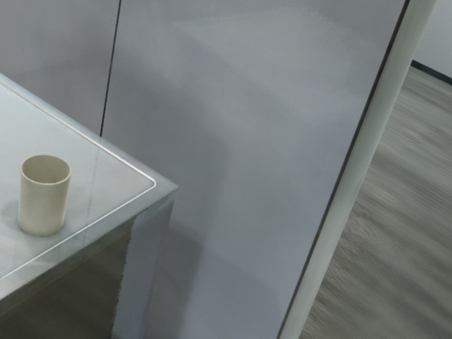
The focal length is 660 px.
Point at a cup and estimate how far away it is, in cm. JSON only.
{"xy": [54, 172], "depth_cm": 111.2}
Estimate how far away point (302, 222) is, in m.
1.349
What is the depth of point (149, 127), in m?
1.647
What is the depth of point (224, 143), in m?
1.460
